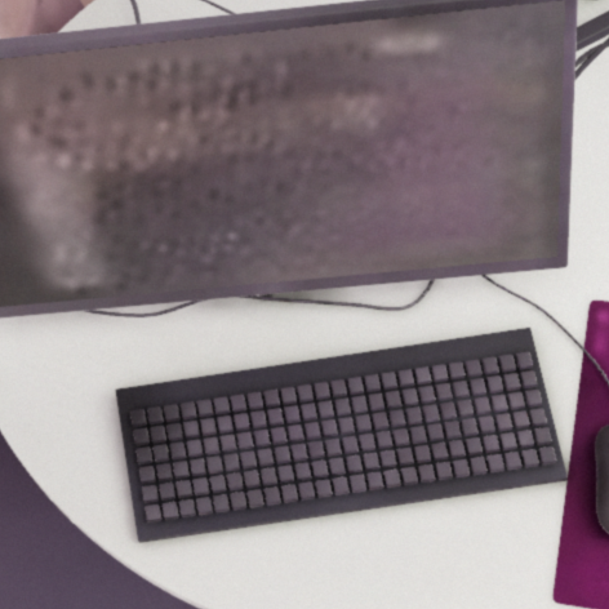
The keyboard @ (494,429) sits 1.74 m from the camera.
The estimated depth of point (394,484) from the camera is 1.73 m.
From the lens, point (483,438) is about 1.74 m away.
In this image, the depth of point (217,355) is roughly 1.83 m.
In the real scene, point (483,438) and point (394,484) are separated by 0.11 m, point to point.
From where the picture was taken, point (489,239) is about 1.74 m away.
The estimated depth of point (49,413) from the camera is 1.82 m.
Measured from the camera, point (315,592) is 1.70 m away.
